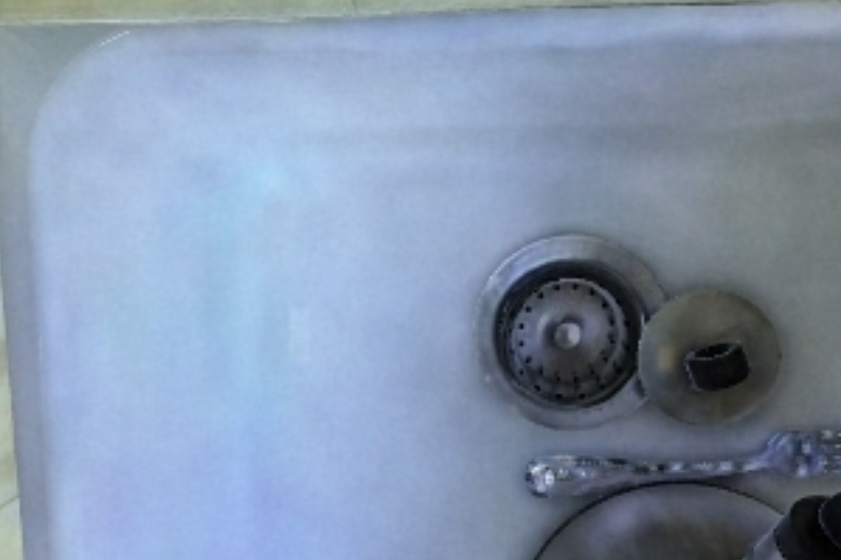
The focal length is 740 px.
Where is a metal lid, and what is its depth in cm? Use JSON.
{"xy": [732, 355], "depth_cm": 37.1}
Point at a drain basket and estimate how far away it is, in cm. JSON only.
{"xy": [592, 336], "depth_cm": 44.5}
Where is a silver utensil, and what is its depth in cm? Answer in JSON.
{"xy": [552, 479], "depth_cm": 43.8}
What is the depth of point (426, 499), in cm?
45.2
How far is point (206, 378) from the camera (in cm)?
40.3
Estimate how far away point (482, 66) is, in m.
0.282
